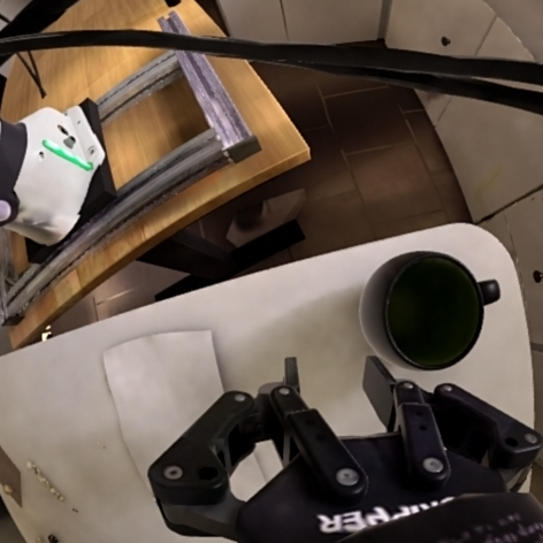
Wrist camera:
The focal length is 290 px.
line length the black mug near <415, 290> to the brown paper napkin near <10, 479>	92cm
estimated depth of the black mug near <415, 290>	29cm
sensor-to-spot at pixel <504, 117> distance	56cm
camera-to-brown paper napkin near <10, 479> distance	38cm
